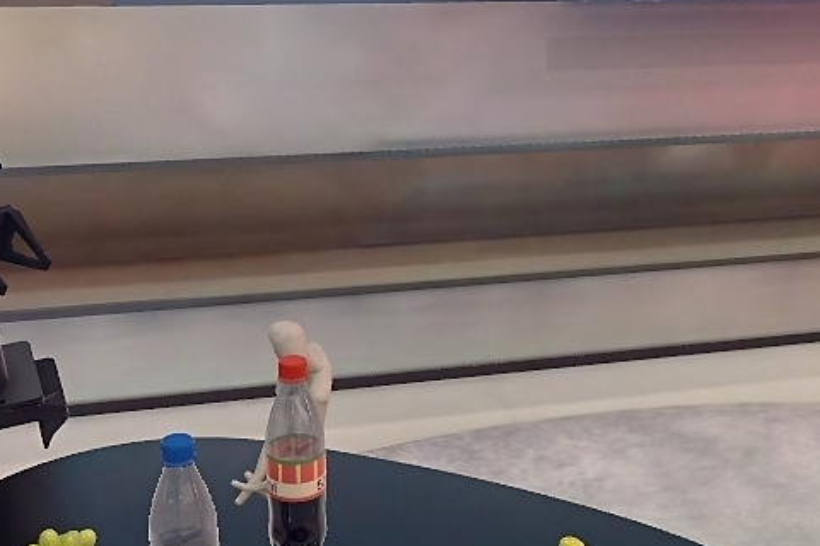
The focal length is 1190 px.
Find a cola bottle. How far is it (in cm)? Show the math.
Position in the image: (296, 473)
Edge pixels: (266, 472), (326, 469)
Apparent size = sqrt((326 - 266)**2 + (472 - 469)**2) = 60 px
Real size ~ 6.3 cm
Distance = focal length * real size / apparent size = 1190 * 6.3 / 60 = 125.0 cm
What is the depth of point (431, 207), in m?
2.837
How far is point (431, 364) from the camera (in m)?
2.665
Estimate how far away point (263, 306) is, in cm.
250.3
